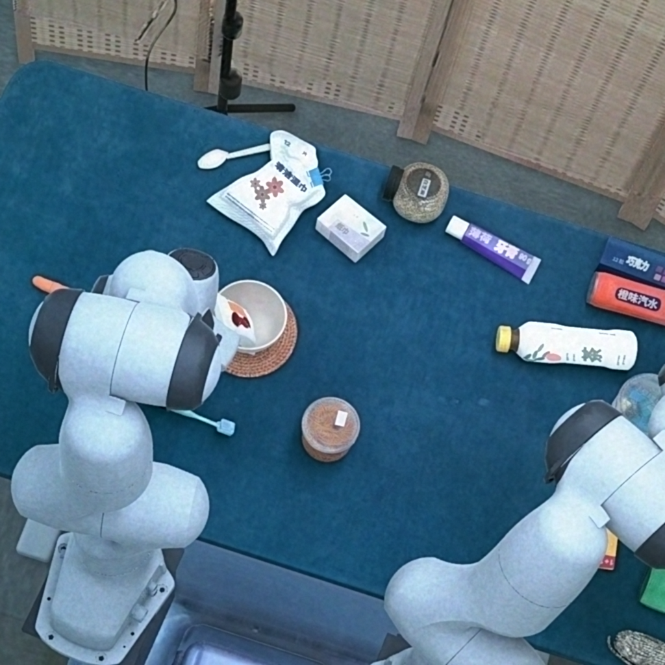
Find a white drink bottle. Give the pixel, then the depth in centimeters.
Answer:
(615, 342), 252.8 centimeters

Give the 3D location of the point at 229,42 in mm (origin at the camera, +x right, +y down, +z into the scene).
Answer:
(-206, -579, 3133)

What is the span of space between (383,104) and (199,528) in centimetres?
167.2

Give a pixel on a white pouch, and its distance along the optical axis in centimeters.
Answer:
[276, 200], 260.3 centimeters

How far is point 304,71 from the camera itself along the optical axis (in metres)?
3.435

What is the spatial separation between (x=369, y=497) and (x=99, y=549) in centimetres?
49.7

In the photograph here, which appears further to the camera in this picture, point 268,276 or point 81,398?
point 268,276

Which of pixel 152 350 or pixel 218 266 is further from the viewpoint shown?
pixel 218 266

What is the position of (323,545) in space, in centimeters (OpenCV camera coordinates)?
(-1.3, 32.6, 240.6)

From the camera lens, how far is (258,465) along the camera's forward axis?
2446mm

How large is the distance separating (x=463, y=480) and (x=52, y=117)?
3.032ft

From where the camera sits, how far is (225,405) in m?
2.480

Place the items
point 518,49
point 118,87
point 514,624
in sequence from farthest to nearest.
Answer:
1. point 518,49
2. point 118,87
3. point 514,624

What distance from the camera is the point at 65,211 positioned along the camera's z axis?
2.588 metres

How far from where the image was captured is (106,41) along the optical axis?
344.8 centimetres

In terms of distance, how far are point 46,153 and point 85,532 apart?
83.9 centimetres

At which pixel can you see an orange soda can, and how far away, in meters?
(653, 301), 2.575 meters

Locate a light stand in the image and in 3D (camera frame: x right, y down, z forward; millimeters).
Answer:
(230, 86), at (-211, -509, 3250)

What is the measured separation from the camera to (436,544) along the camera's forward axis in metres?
2.425

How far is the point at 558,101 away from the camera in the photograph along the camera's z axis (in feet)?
10.744

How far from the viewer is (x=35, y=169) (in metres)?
2.613
